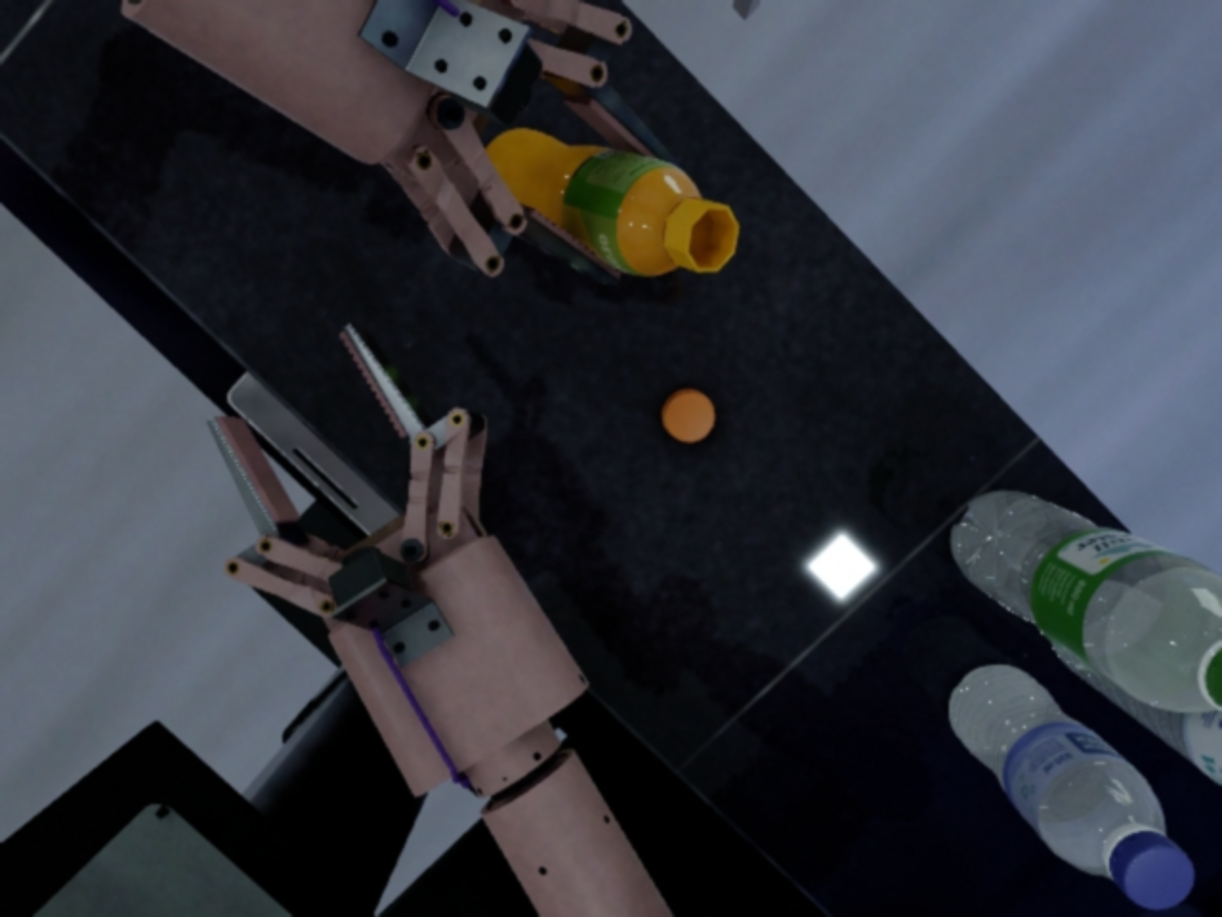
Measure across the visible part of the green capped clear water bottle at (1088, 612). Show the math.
True size ≈ 6.3 cm
Edges: (1071, 657), (1122, 531)
Apparent size = sqrt((1122 - 1071)^2 + (657 - 531)^2) = 136 px
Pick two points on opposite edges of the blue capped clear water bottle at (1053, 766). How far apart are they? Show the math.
True size ≈ 5.7 cm
Edges: (1016, 805), (1091, 729)
Apparent size = sqrt((1091 - 1016)^2 + (805 - 729)^2) = 107 px
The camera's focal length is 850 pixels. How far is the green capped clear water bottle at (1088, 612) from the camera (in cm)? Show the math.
Depth = focal length * true size / apparent size = 850 * 6.3 / 136 = 39.4 cm
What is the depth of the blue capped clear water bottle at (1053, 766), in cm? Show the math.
Depth = focal length * true size / apparent size = 850 * 5.7 / 107 = 45.3 cm
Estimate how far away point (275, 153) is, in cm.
51.4
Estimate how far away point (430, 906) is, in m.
1.024
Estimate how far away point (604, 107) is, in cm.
33.6
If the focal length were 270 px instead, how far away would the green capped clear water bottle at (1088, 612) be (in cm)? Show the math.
Depth = focal length * true size / apparent size = 270 * 6.3 / 136 = 12.5 cm
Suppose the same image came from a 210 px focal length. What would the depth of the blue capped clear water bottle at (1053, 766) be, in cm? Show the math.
Depth = focal length * true size / apparent size = 210 * 5.7 / 107 = 11.2 cm
